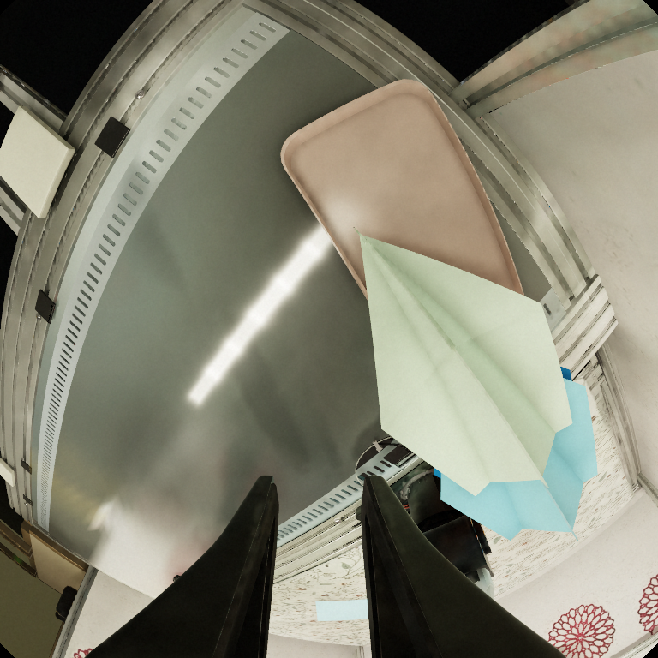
- the point at (230, 618) vs the light blue paper plane at (521, 501) nearer: The point at (230, 618)
- the point at (469, 126)/the point at (406, 479) farther from lens: The point at (406, 479)
- sensor-to-mint paper plane at (445, 366) distance: 18.5cm
- viewer distance to the point at (456, 338): 17.7cm
- estimated depth of the point at (13, 166): 17.0cm
- greater camera distance (the point at (394, 164), the point at (325, 657)): The point at (325, 657)
